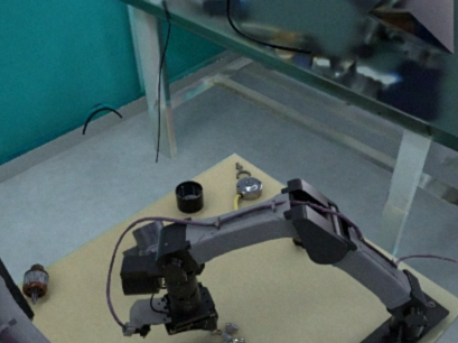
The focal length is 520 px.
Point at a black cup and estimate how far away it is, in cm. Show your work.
Pixel: (190, 192)
Edges: (189, 180), (189, 214)
Size in the image = 214 - 180 = 34 px
Physical size ~ 9.0 cm
Depth = focal length * physical size / size in the image = 520 * 9.0 / 34 = 137.6 cm
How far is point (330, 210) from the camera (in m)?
0.85
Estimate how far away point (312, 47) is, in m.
1.87
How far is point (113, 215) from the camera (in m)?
2.41
